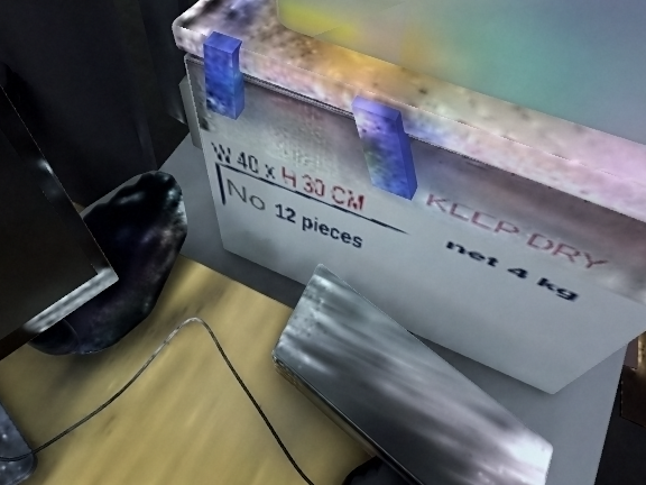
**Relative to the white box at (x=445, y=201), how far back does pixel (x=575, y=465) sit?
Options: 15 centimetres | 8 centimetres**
15 centimetres

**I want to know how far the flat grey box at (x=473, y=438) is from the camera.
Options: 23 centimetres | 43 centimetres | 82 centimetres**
43 centimetres

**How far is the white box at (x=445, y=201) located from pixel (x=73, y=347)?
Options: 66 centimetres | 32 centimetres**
32 centimetres

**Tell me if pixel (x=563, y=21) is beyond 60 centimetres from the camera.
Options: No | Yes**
No

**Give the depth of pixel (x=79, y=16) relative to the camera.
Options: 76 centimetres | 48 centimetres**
48 centimetres

